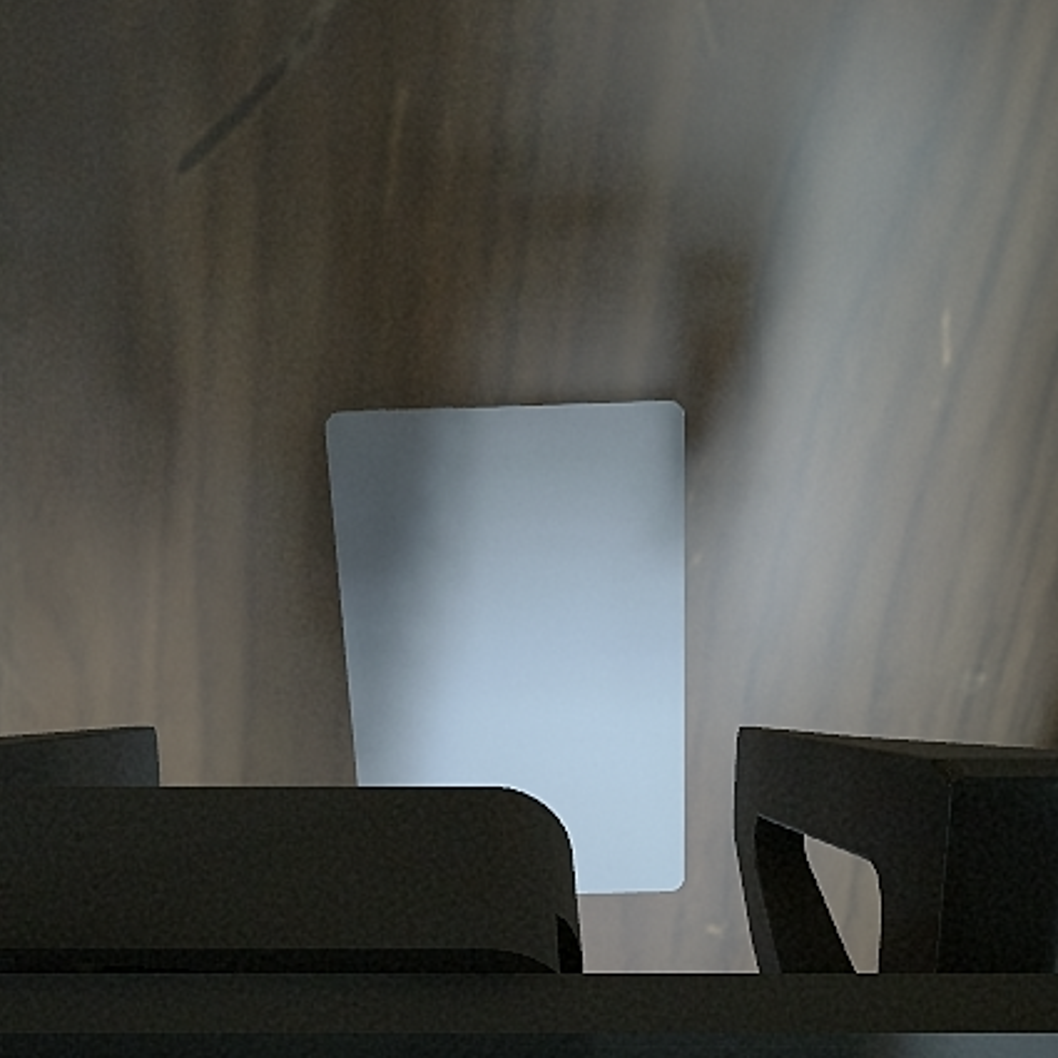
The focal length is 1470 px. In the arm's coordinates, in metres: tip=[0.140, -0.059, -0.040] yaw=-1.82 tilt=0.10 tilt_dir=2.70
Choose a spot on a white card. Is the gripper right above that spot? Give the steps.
White card: pixel (511, 588)
Spot straight below the gripper: (464, 612)
Error right in the picture ≈ 0.007 m
Error up in the picture ≈ 0.004 m
Picture right, in the arm's axes = (cos(yaw), sin(yaw)) = (cos(-1.82), sin(-1.82)) = (-0.247, -0.969)
Picture up, in the arm's axes = (-sin(yaw), cos(yaw)) = (0.969, -0.247)
Move = error right × picture right + error up × picture up = 0.007 × (-0.247, -0.969) + 0.004 × (0.969, -0.247) = (0.002, -0.008) m
Goal = tip + move = (0.140, -0.059) + (0.002, -0.008) = (0.142, -0.067) m
Distance to move = √(0.002² + (-0.008)²) = 0.008 m
Lined up (within 0.02 m)? 0.008 < 0.02, so yes
